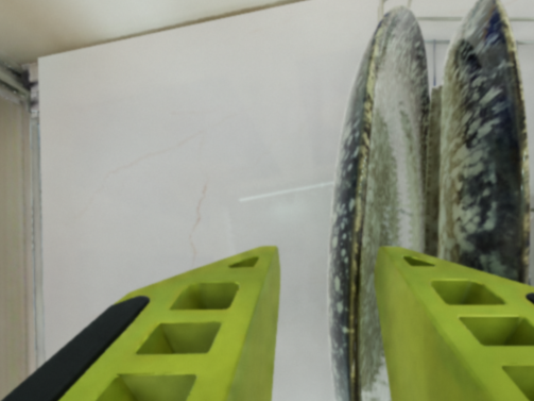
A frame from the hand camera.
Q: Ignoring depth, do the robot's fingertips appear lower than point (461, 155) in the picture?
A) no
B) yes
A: B
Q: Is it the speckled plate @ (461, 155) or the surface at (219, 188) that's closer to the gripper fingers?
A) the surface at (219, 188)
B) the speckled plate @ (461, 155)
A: B
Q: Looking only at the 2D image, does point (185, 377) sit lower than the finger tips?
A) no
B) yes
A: B
